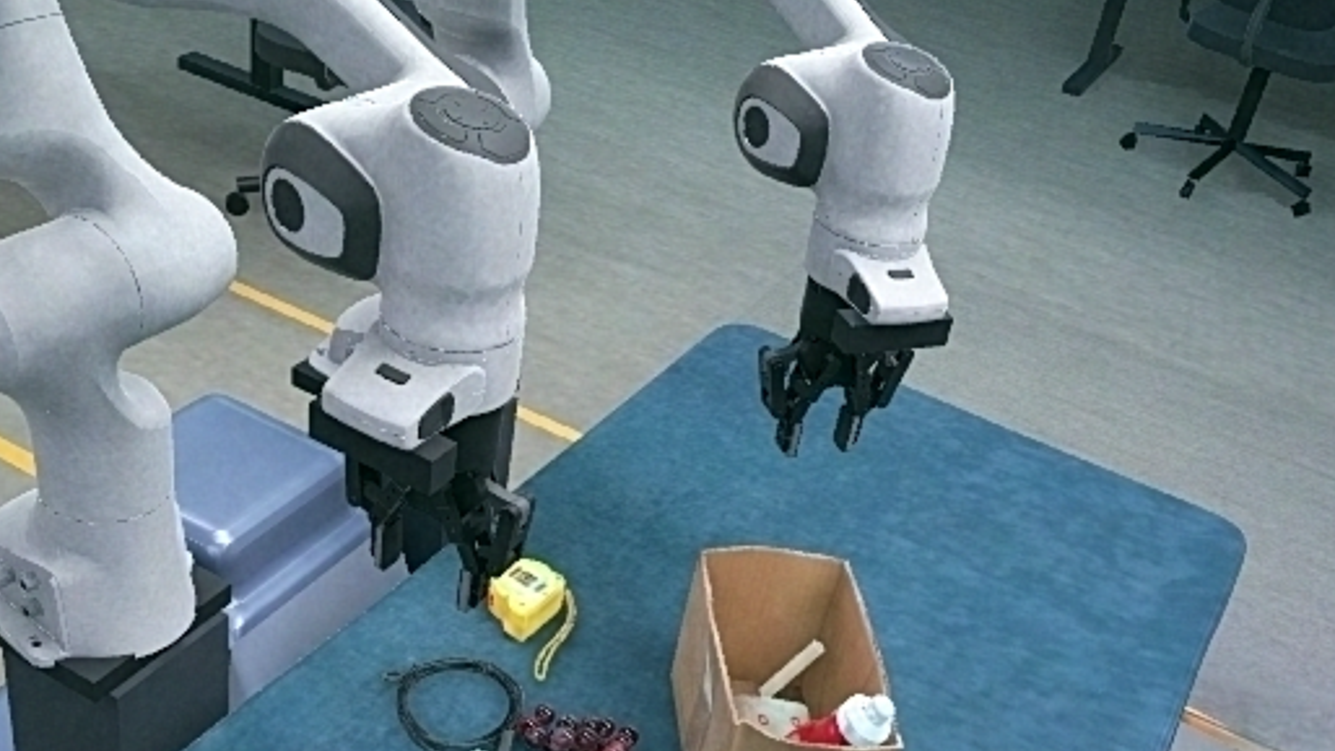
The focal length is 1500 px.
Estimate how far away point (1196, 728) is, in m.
2.629
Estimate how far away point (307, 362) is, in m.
1.730
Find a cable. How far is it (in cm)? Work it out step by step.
Position in the image: (494, 674)
Opposite edges: (397, 703), (521, 715)
Apparent size = √((521 − 397)² + (715 − 703)²) = 125 px
Actual size ≈ 11.0 cm
Depth = focal length × actual size / apparent size = 1500 × 11.0 / 125 = 132.0 cm
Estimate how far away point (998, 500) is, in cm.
175.3
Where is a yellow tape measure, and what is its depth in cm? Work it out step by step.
Position in the image: (518, 593)
Opposite edges: (509, 633), (570, 592)
Apparent size = √((570 − 509)² + (633 − 592)²) = 73 px
Actual size ≈ 7.4 cm
Depth = focal length × actual size / apparent size = 1500 × 7.4 / 73 = 152.1 cm
